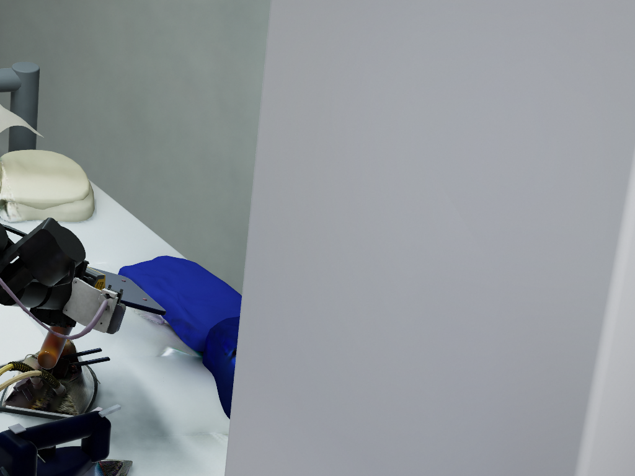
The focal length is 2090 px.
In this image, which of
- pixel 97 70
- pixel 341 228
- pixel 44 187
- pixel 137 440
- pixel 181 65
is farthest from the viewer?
pixel 97 70

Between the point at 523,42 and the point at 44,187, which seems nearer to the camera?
the point at 523,42

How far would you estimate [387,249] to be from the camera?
180.6cm

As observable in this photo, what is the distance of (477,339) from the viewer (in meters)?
1.726

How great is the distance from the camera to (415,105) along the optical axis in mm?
1737

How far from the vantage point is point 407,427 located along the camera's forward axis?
183.1cm

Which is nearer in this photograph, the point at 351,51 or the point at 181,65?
the point at 351,51

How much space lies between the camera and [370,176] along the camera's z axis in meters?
1.808

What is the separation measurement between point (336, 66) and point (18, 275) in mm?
1029

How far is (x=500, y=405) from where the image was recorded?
67.60 inches

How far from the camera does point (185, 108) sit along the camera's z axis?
440.4 centimetres

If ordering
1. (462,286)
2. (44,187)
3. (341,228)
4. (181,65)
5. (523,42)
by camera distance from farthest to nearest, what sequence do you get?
(181,65), (44,187), (341,228), (462,286), (523,42)

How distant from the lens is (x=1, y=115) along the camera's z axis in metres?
3.763

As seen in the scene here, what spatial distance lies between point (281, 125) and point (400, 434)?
0.302 meters

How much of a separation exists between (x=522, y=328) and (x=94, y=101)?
3165 millimetres

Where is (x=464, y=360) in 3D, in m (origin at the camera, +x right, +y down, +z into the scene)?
(0.123, 0.102, 1.746)

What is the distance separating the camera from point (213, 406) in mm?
3115

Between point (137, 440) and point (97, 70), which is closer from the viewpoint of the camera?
point (137, 440)

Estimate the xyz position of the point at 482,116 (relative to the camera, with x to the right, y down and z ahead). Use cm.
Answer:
(13.1, -9.7, 166.9)

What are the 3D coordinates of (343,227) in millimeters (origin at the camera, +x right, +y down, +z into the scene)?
(23, -10, 1854)

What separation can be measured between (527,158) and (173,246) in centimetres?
295.5

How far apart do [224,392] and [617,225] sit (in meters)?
1.597

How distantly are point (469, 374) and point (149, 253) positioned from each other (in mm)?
1850
